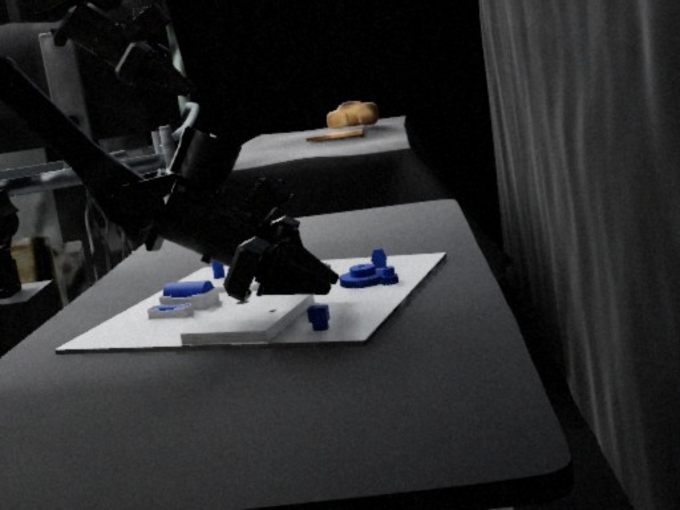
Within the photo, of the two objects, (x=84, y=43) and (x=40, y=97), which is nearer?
(x=40, y=97)

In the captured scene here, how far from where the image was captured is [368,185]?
2.548 metres

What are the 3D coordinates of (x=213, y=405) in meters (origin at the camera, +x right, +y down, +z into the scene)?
(-0.116, 0.138, 0.866)

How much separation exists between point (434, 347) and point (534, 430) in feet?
0.781

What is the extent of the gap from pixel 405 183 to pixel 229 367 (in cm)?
162.1

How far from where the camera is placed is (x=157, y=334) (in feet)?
3.656

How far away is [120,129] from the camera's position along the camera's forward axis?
8.161 ft

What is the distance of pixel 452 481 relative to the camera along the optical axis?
0.652 metres

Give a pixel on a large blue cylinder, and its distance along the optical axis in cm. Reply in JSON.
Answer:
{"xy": [191, 287], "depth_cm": 120.3}

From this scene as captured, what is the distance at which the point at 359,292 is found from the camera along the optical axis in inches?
46.20

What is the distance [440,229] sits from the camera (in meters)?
1.534

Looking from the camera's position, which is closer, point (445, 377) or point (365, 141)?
point (445, 377)

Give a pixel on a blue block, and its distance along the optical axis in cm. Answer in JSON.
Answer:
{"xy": [318, 324], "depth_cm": 103.2}

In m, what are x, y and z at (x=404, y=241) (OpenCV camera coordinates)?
(0.100, -0.022, 1.480)

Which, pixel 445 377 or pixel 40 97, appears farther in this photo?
pixel 40 97

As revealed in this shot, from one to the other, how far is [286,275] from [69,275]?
176.9 centimetres

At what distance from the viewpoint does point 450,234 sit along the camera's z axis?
1480 mm

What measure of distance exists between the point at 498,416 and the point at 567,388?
214.4 centimetres

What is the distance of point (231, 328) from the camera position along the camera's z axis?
3.413 feet
